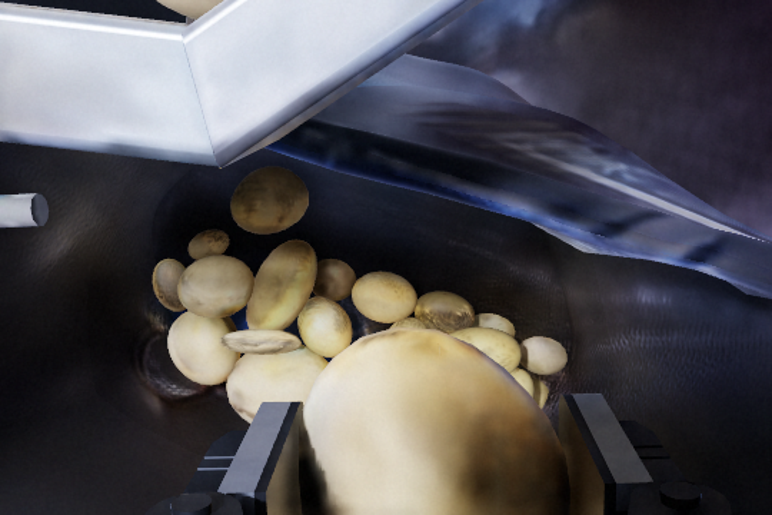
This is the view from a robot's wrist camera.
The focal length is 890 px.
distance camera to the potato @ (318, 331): 21.5 inches
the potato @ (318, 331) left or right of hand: Left
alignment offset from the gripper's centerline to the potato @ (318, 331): Left 2.5 inches, down 3.6 inches
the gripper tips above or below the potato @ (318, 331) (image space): Below
